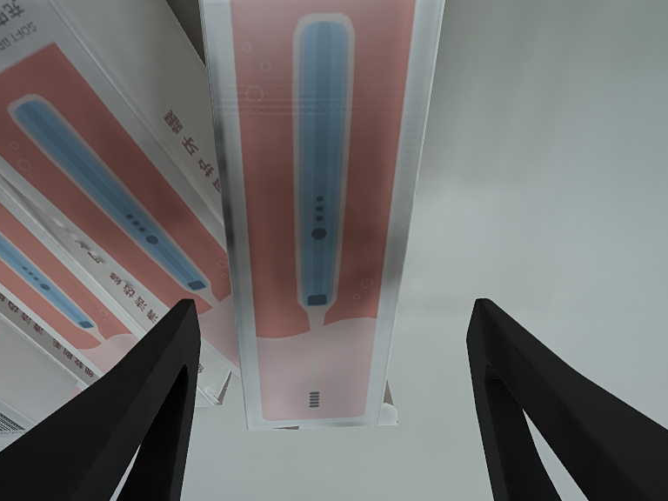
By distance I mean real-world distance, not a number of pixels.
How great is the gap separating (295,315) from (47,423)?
0.089 metres

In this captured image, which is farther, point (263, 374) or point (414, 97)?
point (263, 374)

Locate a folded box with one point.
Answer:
(297, 237)

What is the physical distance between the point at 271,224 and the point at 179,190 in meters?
0.038

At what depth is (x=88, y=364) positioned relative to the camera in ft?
0.823

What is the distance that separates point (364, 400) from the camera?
0.195 m

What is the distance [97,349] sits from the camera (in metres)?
0.240

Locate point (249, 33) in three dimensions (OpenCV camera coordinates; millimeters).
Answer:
(-17, -42, 110)

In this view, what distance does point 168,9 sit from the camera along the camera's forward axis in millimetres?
151

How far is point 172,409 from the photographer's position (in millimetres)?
117

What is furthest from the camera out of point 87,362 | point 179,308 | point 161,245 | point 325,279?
point 87,362

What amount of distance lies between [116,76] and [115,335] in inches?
4.90

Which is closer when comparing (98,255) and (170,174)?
(170,174)

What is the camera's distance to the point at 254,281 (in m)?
0.153

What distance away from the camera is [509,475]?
0.373 ft

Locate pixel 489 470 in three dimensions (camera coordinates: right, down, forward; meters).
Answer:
(0.033, 0.047, 0.122)

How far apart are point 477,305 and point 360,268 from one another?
0.037m

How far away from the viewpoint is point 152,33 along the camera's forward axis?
148 mm
